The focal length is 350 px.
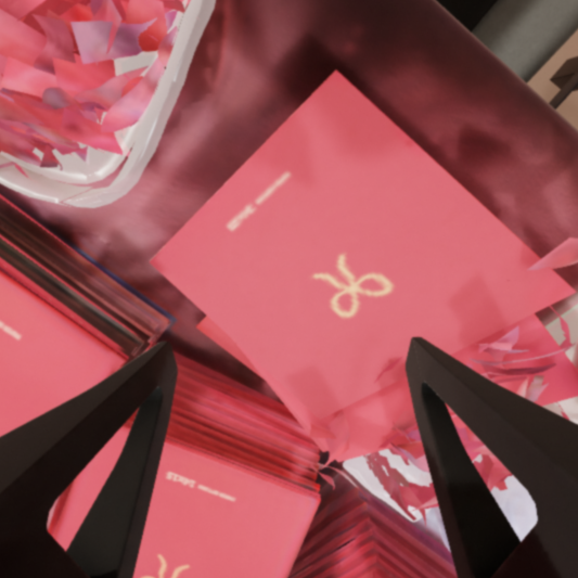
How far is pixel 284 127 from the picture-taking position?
0.168 meters

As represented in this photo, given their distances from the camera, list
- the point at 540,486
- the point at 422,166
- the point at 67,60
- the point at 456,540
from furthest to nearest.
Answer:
the point at 67,60
the point at 422,166
the point at 456,540
the point at 540,486

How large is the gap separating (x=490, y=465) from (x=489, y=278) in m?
0.120

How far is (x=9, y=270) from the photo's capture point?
20.4cm

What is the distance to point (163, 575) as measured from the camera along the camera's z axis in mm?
210

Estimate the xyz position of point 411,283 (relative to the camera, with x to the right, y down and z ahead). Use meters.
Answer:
(0.059, -0.002, 0.169)

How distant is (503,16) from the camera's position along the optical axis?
1.938ft

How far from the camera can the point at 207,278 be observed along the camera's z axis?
19.2 centimetres

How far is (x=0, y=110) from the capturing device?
173 mm

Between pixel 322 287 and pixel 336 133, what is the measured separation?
2.86 inches

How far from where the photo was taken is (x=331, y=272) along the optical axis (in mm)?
176

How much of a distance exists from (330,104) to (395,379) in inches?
5.37

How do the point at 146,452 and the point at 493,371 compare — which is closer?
the point at 146,452

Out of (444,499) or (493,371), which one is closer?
(444,499)

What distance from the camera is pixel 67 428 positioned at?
0.217 feet

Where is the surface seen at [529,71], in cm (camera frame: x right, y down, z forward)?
(41.8, -37.6, 61.4)

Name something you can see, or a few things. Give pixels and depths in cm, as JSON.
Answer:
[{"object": "white container", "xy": [84, 171], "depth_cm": 21.8}]
